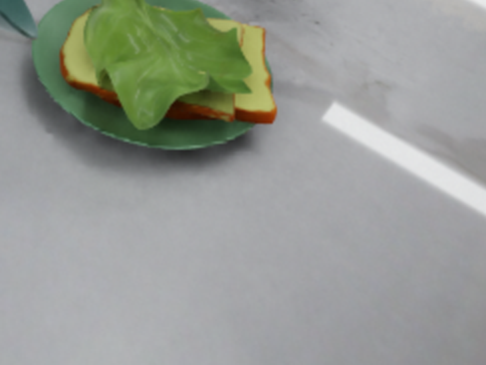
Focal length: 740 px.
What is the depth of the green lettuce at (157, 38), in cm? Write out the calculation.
Physical size ~ 9.1 cm
Opposite edges: (91, 61), (207, 22)
Size in the image = sqrt((207 - 91)**2 + (61 - 22)**2) = 122 px
Depth = focal length * physical size / size in the image = 740 * 9.1 / 122 = 55.2 cm
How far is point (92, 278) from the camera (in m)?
0.423
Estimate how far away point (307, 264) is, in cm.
47.1
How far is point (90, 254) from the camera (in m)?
0.434
